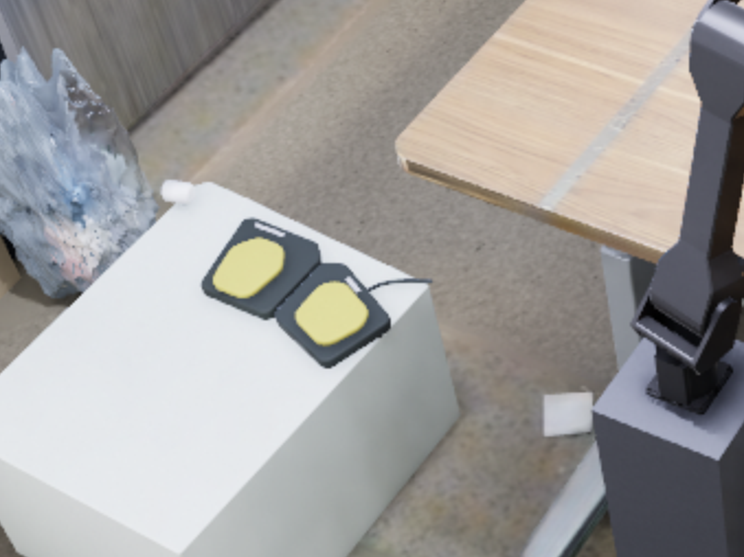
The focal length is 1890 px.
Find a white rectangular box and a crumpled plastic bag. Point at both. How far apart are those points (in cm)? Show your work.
White rectangular box: pixel (249, 411), depth ≈ 264.5 cm
Crumpled plastic bag: pixel (38, 174), depth ≈ 300.3 cm
Gap in the image plane ≈ 53.1 cm
Depth gap = 300.3 - 264.5 = 35.8 cm
Total distance = √(gap in the image plane² + depth gap²) = √(53.1² + 35.8²) = 64.0 cm
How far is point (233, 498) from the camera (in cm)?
255.0
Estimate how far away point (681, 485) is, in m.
1.846
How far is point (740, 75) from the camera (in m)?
1.594
